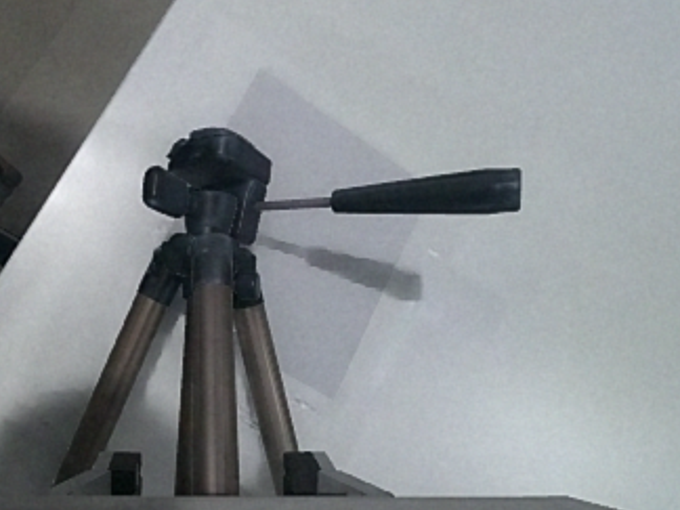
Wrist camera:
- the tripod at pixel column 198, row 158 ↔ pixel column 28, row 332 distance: 15 centimetres
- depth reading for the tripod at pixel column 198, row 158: 26 centimetres
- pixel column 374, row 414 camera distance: 35 centimetres
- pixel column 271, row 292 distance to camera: 33 centimetres
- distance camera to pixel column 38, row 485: 25 centimetres
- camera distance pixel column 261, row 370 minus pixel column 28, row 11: -64 centimetres
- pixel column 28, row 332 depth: 25 centimetres
